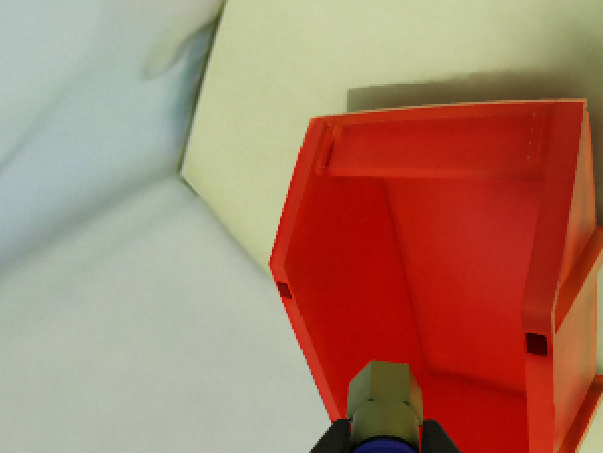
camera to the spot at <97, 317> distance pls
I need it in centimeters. Roughly 28.9 centimeters from the viewpoint.
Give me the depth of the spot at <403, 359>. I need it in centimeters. Somewhere near 24.3 centimeters.
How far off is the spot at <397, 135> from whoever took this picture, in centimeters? Close to 16.9 centimeters.
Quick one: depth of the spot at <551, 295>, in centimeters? About 11.3 centimeters.
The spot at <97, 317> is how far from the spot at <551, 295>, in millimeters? Straight line: 260 millimeters.
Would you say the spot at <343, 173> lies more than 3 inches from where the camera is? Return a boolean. true
